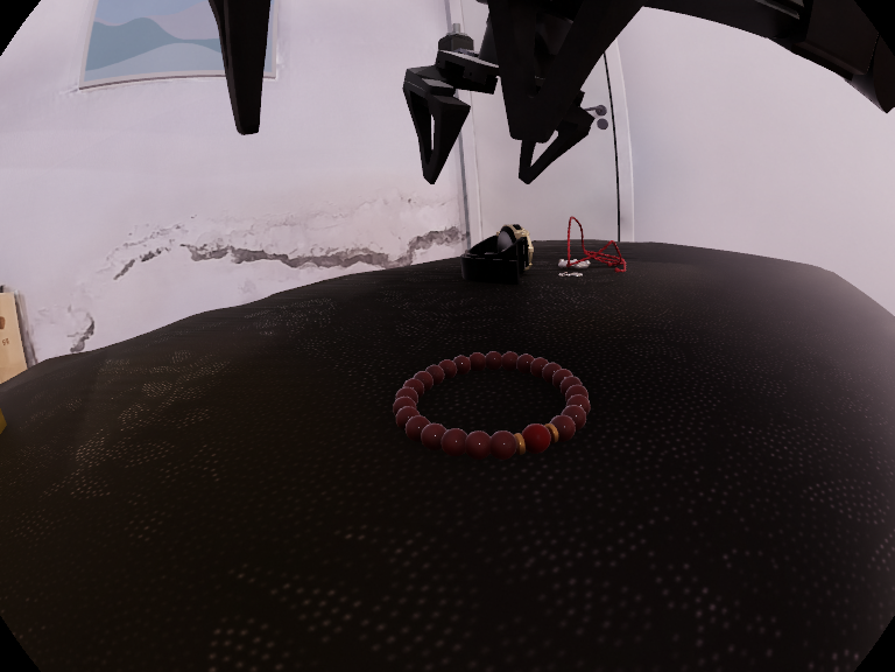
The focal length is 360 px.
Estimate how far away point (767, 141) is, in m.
0.839
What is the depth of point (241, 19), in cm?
3.6
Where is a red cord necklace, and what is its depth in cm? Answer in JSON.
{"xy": [577, 263], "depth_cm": 33.0}
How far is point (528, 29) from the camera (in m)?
0.093
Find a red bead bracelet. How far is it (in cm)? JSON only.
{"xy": [505, 443], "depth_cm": 8.6}
